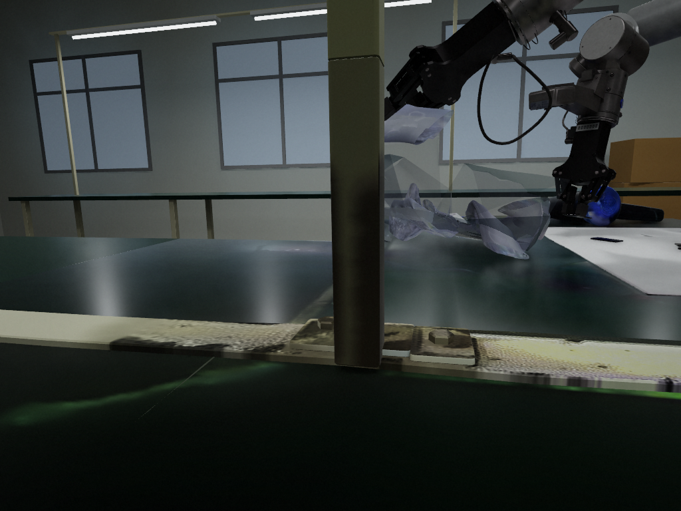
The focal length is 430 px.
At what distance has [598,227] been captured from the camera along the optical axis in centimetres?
80.5

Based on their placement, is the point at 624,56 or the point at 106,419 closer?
the point at 106,419

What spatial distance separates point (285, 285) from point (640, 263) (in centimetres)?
39.8

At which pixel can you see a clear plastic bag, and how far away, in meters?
(408,200), 0.503 meters

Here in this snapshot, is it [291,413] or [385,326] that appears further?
[385,326]

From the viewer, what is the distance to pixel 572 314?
0.32 metres

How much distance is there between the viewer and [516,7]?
1.258 feet

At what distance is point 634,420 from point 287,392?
0.514 ft

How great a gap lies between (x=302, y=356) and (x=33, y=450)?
0.13 metres

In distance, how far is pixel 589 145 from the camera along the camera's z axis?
672 mm

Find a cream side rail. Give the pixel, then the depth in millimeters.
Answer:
[618,360], 234 millimeters

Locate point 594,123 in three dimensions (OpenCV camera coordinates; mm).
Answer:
(397, -207, 670)

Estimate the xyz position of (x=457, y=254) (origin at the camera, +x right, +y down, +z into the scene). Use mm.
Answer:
(155, -1, 567)

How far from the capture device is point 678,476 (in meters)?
0.15

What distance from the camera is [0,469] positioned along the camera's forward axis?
0.16 m

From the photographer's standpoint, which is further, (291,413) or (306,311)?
(306,311)

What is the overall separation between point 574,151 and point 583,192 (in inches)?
2.84

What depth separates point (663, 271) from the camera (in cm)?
44.3

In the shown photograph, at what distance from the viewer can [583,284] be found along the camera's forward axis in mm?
402
